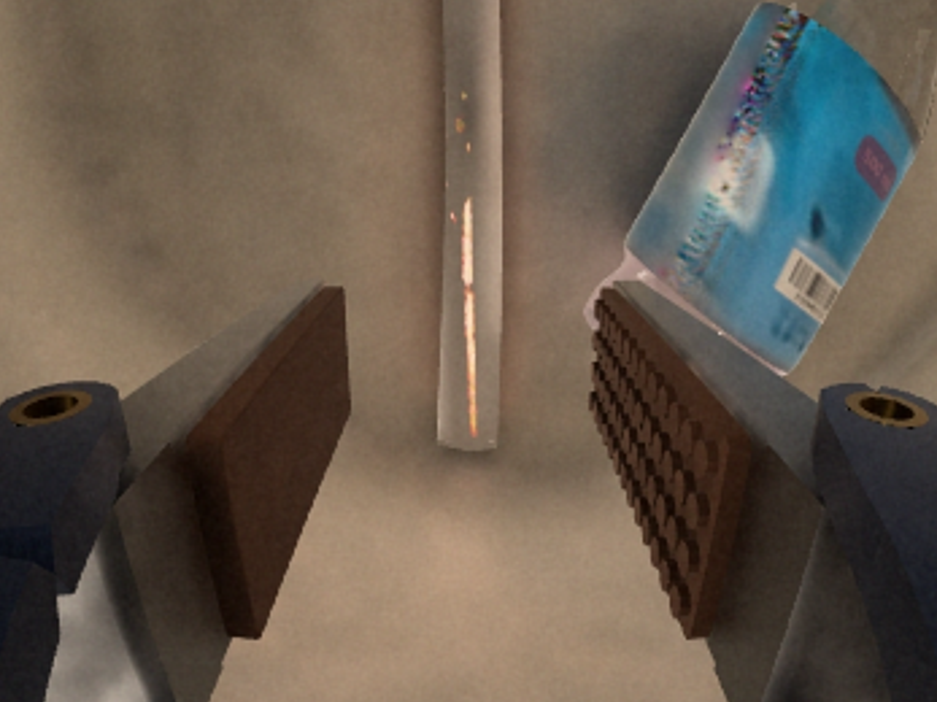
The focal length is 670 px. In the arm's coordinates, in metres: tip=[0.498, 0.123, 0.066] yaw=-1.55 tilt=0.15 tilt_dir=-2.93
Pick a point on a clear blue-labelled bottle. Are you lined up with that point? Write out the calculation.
Clear blue-labelled bottle: at (816, 193)
Spot straight below the gripper: (459, 195)
Gap right in the image ≈ 0.089 m
Gap up in the image ≈ 0.014 m
Image right, in the arm's axes = (cos(yaw), sin(yaw)) = (cos(-1.55), sin(-1.55)) = (0.021, -1.000)
Image up, in the arm's axes = (-sin(yaw), cos(yaw)) = (1.000, 0.021)
Move = gap right · image right + gap up · image up = 0.089 · (0.021, -1.000) + 0.014 · (1.000, 0.021) = (0.016, -0.089) m
Goal = tip + move = (0.498, 0.123) + (0.016, -0.089) = (0.514, 0.034) m
Distance to move = √(0.016² + (-0.089)²) = 0.090 m
Lined up (within 0.02 m)? 0.090 ≥ 0.02, so no
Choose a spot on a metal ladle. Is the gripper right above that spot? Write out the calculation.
Metal ladle: at (476, 4)
Spot straight below the gripper: (459, 195)
Gap right in the image ≈ 0.004 m
Gap up in the image ≈ 0.056 m
Image right, in the arm's axes = (cos(yaw), sin(yaw)) = (cos(-1.55), sin(-1.55)) = (0.021, -1.000)
Image up, in the arm's axes = (-sin(yaw), cos(yaw)) = (1.000, 0.021)
Move = gap right · image right + gap up · image up = 0.004 · (0.021, -1.000) + 0.056 · (1.000, 0.021) = (0.056, -0.003) m
Goal = tip + move = (0.498, 0.123) + (0.056, -0.003) = (0.554, 0.120) m
Distance to move = √(0.056² + (-0.003)²) = 0.056 m
Lined up (within 0.02 m)? 0.056 ≥ 0.02, so no
